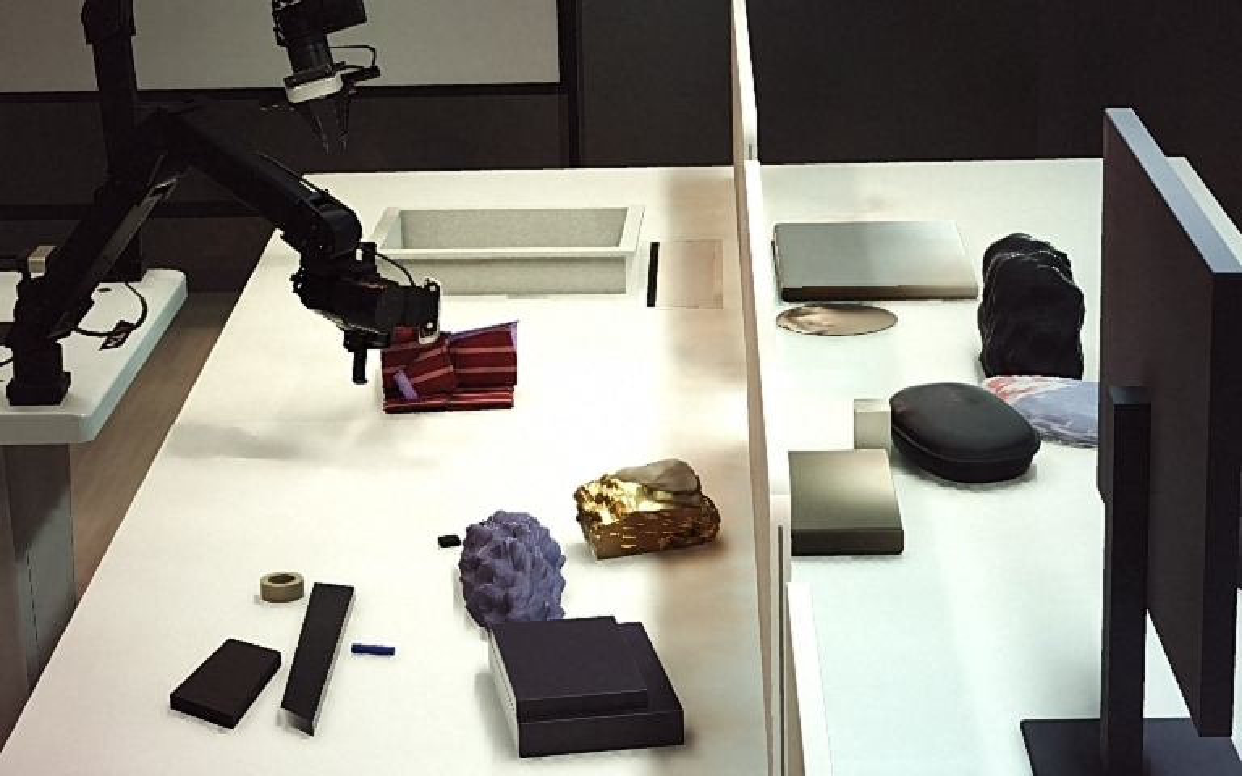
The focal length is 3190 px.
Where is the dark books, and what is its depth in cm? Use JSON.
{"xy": [565, 713], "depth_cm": 279.6}
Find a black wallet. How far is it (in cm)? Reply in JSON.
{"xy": [217, 676], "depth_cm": 296.0}
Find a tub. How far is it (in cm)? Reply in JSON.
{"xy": [516, 241], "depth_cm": 458.5}
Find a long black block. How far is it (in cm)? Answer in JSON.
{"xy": [333, 618], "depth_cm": 310.2}
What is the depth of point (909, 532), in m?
3.353
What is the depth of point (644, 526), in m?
3.285
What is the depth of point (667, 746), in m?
2.809
